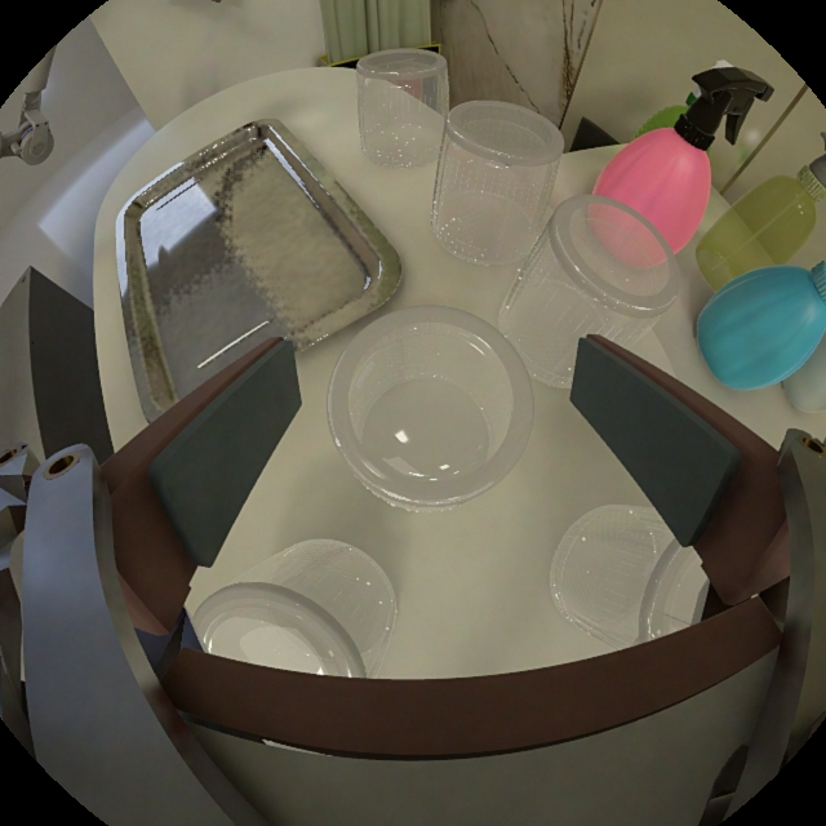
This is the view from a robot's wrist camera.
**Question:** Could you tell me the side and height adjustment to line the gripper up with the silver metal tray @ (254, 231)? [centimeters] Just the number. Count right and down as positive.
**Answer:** -13.4, -5.3

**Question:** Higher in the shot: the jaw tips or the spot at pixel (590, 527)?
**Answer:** the jaw tips

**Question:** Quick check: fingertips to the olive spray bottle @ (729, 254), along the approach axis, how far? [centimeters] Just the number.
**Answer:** 14.3

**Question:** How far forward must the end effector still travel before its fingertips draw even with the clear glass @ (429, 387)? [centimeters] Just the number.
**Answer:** 0.5

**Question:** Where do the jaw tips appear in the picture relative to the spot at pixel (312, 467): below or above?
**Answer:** above

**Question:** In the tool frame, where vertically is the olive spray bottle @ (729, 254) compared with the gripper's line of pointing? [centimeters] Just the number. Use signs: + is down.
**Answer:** -6.5

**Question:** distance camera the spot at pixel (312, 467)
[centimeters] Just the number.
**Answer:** 20.0

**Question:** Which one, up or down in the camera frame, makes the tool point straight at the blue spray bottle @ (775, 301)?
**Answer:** up

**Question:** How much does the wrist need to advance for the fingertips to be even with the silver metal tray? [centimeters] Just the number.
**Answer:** 17.8

